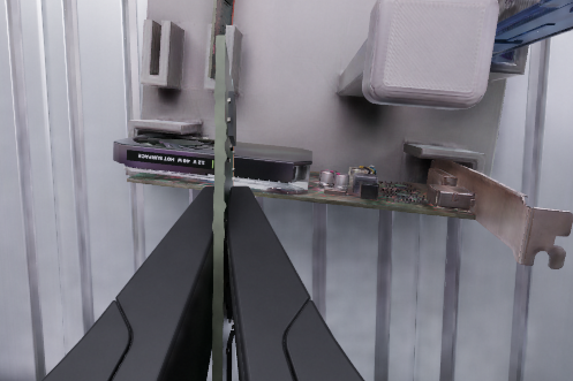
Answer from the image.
Moving straight along its axis, the tool tip reaches the level of the gpu at pixel 484,199 after 0.05 m.
Centering the tool tip on the gpu at pixel 484,199 calls for a sideways translation of 0.10 m to the right.
